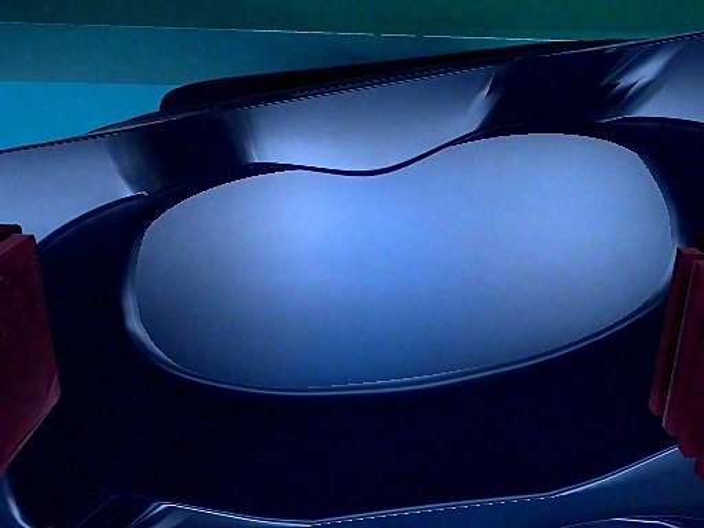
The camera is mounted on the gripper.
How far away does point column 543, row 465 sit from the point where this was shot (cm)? 17.8
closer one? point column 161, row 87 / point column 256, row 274 point column 256, row 274
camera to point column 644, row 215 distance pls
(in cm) 19.7
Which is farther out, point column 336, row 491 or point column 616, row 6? point column 616, row 6
